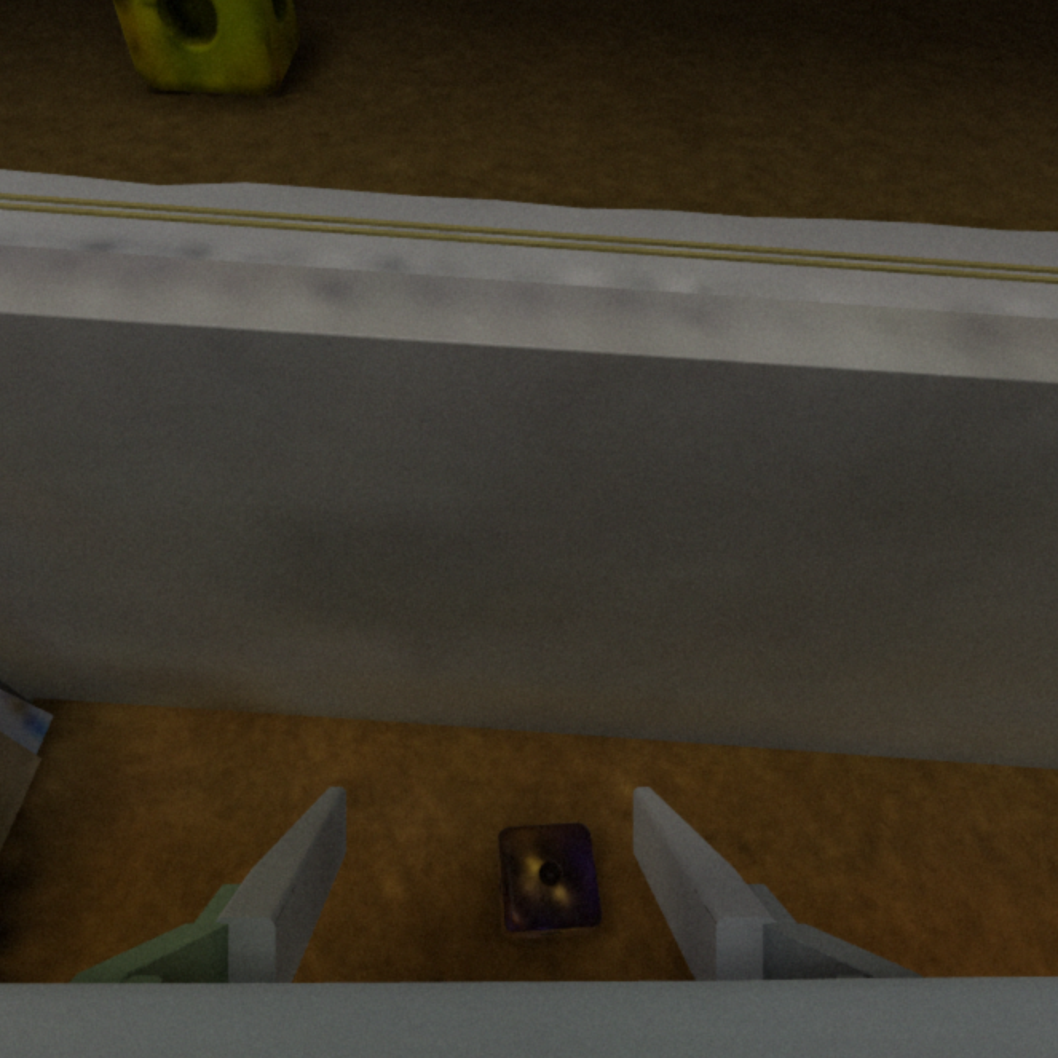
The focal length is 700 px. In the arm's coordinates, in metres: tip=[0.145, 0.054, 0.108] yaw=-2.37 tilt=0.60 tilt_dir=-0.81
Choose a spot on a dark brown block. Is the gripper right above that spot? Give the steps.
Dark brown block: at (543, 857)
Where the gripper would land: (481, 893)
Offset right in the image ≈ 0.023 m
Offset up in the image ≈ 0.007 m
Image right, in the arm's axes = (cos(yaw), sin(yaw)) = (cos(-2.37), sin(-2.37)) = (-0.717, -0.697)
Image up, in the arm's axes = (-sin(yaw), cos(yaw)) = (0.697, -0.717)
Move = offset right * image right + offset up * image up = 0.023 * (-0.717, -0.697) + 0.007 * (0.697, -0.717) = (-0.012, -0.021) m
New position = tip + move = (0.145, 0.054) + (-0.012, -0.021) = (0.133, 0.033) m
Distance to move = sqrt((-0.012)^2 + (-0.021)^2) = 0.024 m
Lined up (within 0.02 m)? 0.024 >= 0.02, so no
